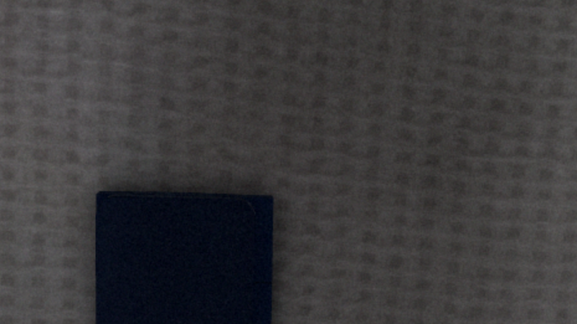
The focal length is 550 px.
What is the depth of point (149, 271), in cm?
20.2
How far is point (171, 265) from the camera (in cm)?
20.2
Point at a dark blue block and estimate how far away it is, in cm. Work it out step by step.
Location: (171, 282)
Edges: (95, 276), (271, 279)
Span in the image = sqrt((271 - 95)**2 + (279 - 276)**2) = 176 px
Actual span ~ 6.5 cm
Depth = focal length * actual span / span in the image = 550 * 6.5 / 176 = 20.3 cm
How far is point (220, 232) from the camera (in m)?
0.201
